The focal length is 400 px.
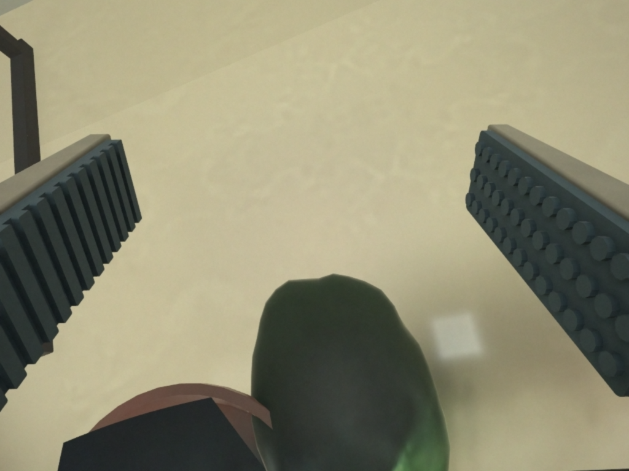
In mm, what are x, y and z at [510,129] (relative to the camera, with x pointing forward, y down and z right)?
(84, -22, 41)

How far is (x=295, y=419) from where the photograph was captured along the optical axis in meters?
0.426

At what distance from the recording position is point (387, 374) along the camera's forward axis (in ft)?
1.388

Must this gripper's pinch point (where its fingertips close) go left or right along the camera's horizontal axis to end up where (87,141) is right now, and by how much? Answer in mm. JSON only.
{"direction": "left", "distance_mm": 43}

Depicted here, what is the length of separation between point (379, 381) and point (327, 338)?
7.1 cm

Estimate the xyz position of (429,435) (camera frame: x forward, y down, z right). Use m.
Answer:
(0.407, 0.203, 0.117)

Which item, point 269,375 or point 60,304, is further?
point 269,375

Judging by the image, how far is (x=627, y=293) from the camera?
0.048 m

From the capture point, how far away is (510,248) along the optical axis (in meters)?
0.074

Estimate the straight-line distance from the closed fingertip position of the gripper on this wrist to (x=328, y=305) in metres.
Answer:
0.378

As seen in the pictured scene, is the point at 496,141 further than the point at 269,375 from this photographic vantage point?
No

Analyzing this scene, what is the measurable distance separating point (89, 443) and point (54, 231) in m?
0.450

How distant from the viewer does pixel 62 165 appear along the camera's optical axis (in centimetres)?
7.0

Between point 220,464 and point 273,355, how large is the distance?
119mm

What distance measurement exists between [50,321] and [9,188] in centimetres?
2.1

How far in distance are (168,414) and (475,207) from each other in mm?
420

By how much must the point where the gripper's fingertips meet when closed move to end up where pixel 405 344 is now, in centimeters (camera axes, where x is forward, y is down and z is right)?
(34.5, 14.2, 10.5)

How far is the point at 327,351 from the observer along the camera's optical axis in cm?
44.0

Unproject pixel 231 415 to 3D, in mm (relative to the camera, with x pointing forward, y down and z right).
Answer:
(484, 217, -100)

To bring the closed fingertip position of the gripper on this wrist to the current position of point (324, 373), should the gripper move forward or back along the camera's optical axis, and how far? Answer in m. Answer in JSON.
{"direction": "forward", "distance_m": 0.330}

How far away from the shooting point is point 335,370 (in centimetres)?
43.0

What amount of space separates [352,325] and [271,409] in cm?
12.8

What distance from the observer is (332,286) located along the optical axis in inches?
18.99

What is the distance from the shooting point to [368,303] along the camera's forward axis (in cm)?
46.5

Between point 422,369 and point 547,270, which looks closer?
point 547,270
